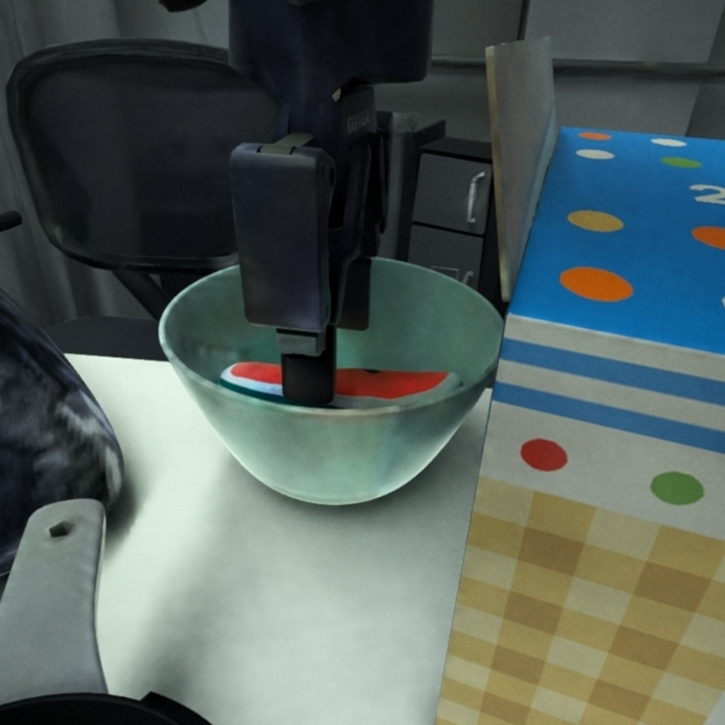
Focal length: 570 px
For this image, is the spot at pixel 451,562 less than 7.2 in away from the camera? (yes/no)
no
Which sits further from the lens, the spot at pixel 489,439 or the spot at pixel 390,337? Use a full sentence.
Of the spot at pixel 390,337 and the spot at pixel 489,439, the one farther from the camera is the spot at pixel 390,337.
Depth to the spot at pixel 264,1, please. I need it in inches. Use a full sentence.
The spot at pixel 264,1 lies at roughly 7.0 in from the camera.
I'd like the distance from the camera to the spot at pixel 476,167. I need it in inches. Tell me briefly.
The depth of the spot at pixel 476,167 is 57.6 in.
